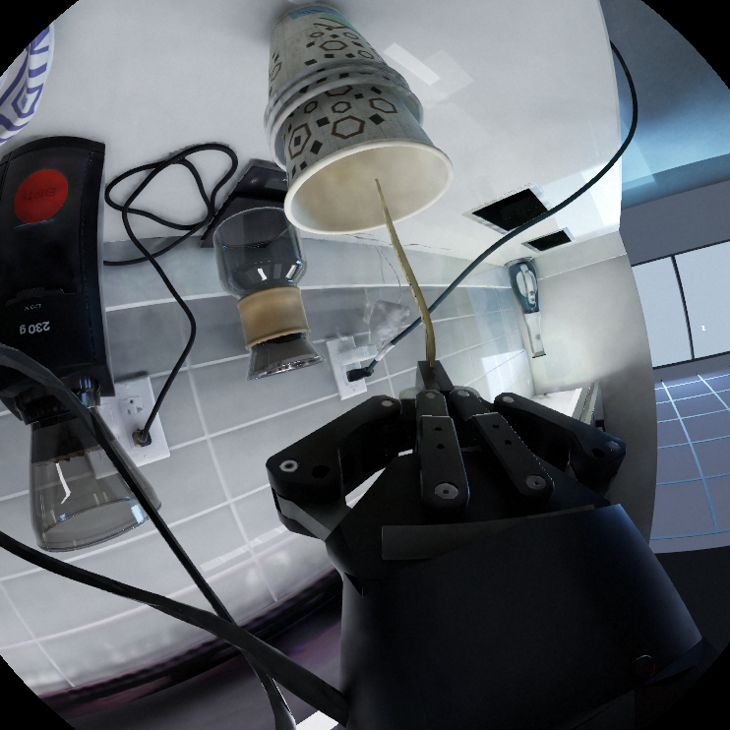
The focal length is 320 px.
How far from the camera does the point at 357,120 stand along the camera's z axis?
0.11 m

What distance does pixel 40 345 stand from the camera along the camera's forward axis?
5.48 inches

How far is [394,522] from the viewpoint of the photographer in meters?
0.07

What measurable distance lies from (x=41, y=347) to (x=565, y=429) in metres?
0.30

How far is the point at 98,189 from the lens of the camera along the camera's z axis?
168 mm

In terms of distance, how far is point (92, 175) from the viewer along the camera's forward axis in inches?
6.30

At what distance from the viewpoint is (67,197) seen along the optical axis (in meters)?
0.14

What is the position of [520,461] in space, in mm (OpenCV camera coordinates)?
(44, 27, 80)

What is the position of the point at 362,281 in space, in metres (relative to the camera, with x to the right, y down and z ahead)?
(-0.005, -0.177, 0.662)

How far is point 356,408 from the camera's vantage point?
118 mm

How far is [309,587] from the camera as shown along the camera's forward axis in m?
0.45

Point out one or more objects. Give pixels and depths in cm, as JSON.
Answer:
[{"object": "glass coffee carafe", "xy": [265, 288], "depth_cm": 37.5}, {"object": "black scale", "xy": [261, 190], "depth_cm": 34.5}, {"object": "paper cup", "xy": [297, 85], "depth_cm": 10.8}, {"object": "black power cord", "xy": [140, 441], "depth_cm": 30.7}, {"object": "power cable", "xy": [457, 280], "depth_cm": 44.6}, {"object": "cream fork", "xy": [393, 236], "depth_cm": 14.2}]

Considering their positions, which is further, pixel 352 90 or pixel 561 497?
pixel 352 90

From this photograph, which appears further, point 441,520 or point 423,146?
point 423,146

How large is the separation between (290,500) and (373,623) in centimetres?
5.2

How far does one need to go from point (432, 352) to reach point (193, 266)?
0.41 meters

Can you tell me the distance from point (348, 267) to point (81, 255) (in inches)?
20.70

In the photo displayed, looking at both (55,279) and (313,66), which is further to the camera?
(55,279)
